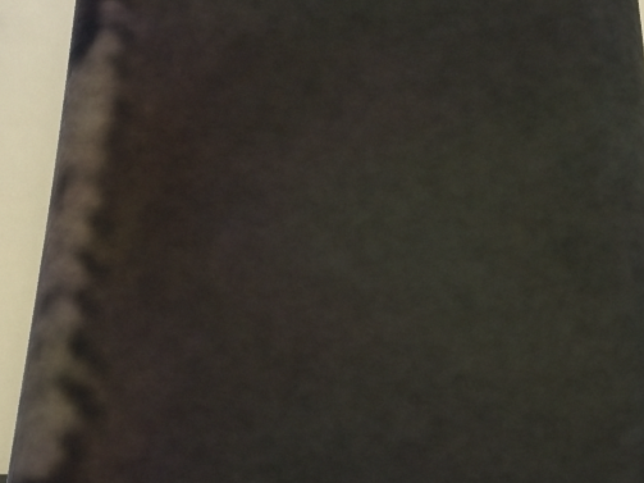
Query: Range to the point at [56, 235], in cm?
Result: 7.1 cm.
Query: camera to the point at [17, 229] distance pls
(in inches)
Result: 4.4 in.
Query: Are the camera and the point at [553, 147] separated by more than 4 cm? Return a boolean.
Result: True
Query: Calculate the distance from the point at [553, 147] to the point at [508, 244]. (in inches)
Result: 0.4 in.
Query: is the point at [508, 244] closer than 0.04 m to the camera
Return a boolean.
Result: False
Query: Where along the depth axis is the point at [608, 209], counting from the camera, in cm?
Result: 6.9 cm.
